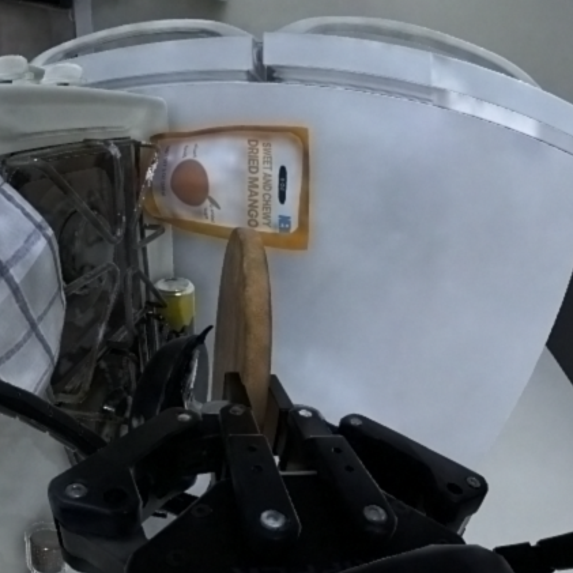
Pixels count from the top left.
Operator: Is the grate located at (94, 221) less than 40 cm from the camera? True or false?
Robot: true
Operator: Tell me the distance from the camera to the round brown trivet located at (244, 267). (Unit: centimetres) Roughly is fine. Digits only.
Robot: 17
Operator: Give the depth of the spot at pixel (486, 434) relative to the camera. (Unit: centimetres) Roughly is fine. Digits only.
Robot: 61
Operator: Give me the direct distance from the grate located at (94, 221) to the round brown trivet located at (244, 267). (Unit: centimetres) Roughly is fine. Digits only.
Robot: 16
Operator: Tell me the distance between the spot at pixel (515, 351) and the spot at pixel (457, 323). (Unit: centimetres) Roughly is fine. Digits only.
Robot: 13
